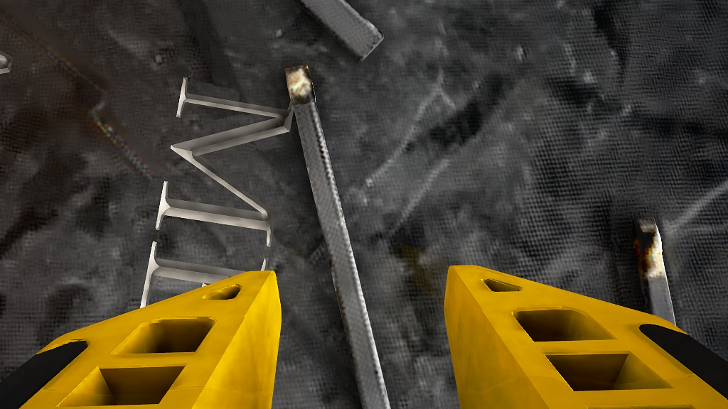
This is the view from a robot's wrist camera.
Q1. How much depth separates point <590, 347> from the chisel seen at <362, 338>?
(A) 2.4 cm
(B) 4.1 cm
(C) 7.0 cm
A1. C

Q2. Give me the depth of point <547, 50>.
(A) 7.0 cm
(B) 3.4 cm
(C) 1.7 cm
(D) 14.2 cm
A2. D

Q3. Estimate the true distance between the chisel seen at <362, 338> and point <590, 347>.
(A) 4.1 cm
(B) 7.8 cm
A3. B

Q4. how about point <61, 109>, is it farther than 7.6 cm from the camera
(A) No
(B) Yes
A4. B

Q5. From where this photo was taken, how far away is point <279, 377>?
(A) 3.7 cm
(B) 25.4 cm
(C) 13.4 cm
(D) 7.0 cm
A5. C

Q6. Tell me if point <58, 19> is beyond 20 cm from the camera.
(A) Yes
(B) No
A6. B

Q7. Could you tell me how far apart point <680, 10> and point <237, 8> really are?
(A) 29.9 cm
(B) 13.2 cm
(C) 45.1 cm
(D) 19.9 cm
A7. B

Q8. Find the depth of point <237, 8>.
(A) 6.7 cm
(B) 13.7 cm
A8. B

